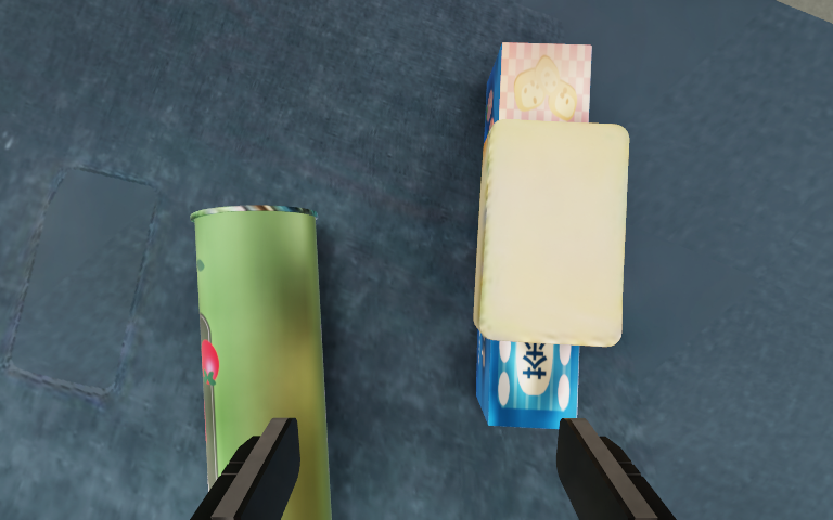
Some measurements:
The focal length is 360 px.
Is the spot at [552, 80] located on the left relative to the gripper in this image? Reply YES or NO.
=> NO.
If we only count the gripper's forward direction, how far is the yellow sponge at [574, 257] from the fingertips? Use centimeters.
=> Roughly 6.6 cm.
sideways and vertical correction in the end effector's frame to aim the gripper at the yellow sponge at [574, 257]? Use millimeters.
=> Right: 75 mm, up: 47 mm.
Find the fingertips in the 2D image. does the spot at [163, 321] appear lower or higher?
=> Higher.
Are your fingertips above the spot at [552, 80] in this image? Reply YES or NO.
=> NO.
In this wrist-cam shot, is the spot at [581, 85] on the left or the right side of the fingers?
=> Right.
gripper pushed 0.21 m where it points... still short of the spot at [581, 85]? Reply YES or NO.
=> NO.
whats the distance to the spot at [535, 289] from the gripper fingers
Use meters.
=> Roughly 0.089 m.
